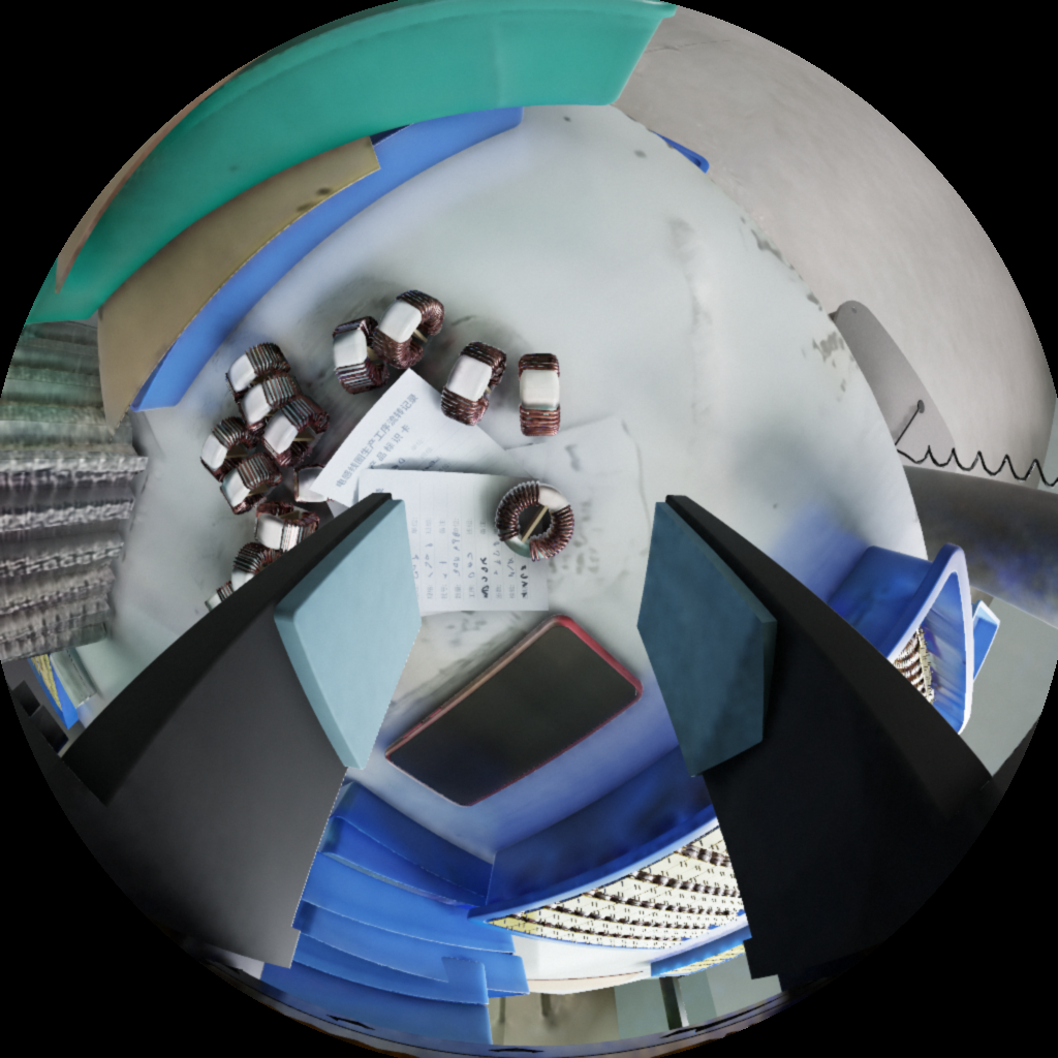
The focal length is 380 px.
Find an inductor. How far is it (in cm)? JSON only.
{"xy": [551, 501], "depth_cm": 16.7}
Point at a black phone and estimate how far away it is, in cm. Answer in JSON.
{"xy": [485, 740], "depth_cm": 21.0}
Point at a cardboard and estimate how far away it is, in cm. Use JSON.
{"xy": [223, 231], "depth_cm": 10.7}
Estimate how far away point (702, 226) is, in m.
0.149
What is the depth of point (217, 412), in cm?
17.4
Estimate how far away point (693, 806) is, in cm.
16.6
